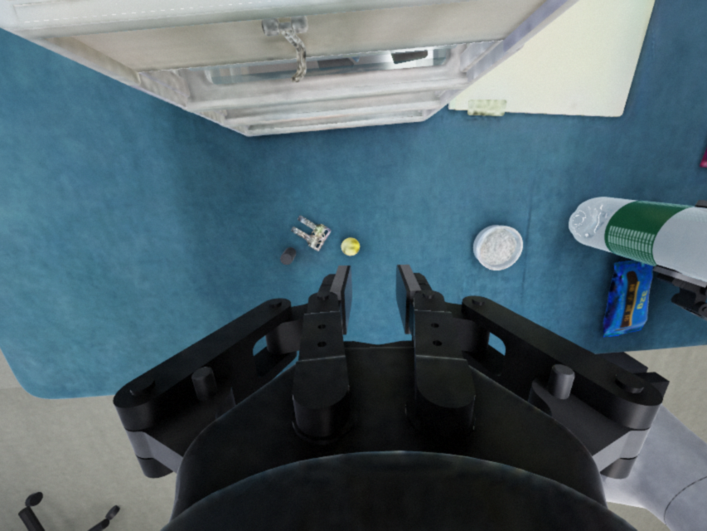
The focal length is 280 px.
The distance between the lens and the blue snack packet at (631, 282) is 37.7 cm.
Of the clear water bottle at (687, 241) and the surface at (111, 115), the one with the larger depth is the surface at (111, 115).
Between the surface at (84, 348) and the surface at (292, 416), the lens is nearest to the surface at (292, 416).
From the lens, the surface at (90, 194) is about 34.1 cm away.
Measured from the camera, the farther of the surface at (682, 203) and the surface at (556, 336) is the surface at (682, 203).
